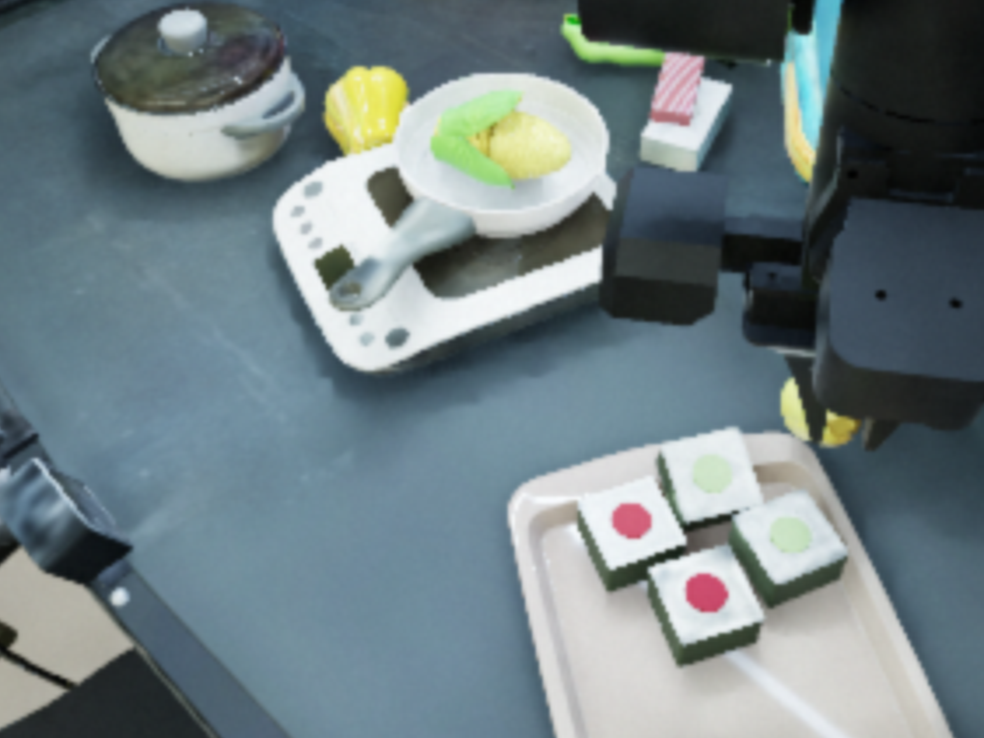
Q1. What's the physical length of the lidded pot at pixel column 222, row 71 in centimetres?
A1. 11.3 centimetres.

